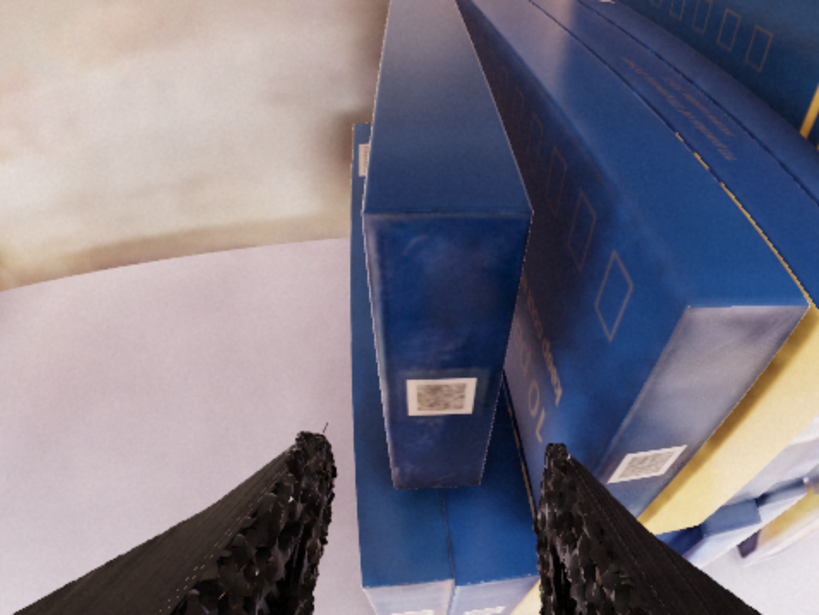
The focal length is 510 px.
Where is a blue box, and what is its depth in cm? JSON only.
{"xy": [454, 301], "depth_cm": 9.1}
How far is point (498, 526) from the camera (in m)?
0.149
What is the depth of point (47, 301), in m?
0.336
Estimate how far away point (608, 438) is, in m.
0.095
